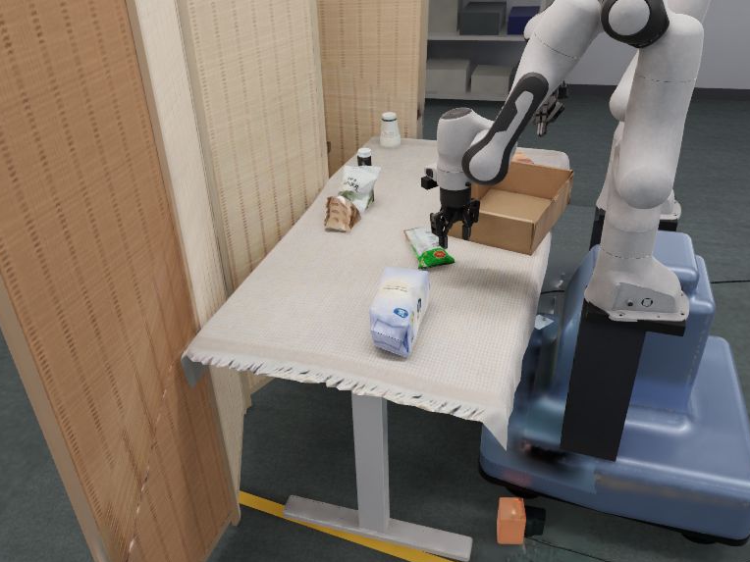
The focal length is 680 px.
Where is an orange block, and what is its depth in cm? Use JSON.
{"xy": [513, 517], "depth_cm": 187.3}
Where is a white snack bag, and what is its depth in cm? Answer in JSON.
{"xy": [354, 179], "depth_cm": 208.2}
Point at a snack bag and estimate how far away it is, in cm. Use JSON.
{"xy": [425, 245], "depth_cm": 184.0}
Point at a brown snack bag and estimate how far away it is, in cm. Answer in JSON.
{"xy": [342, 216], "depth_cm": 202.6}
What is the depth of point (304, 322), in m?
1.638
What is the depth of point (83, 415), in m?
1.322
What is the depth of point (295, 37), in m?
2.054
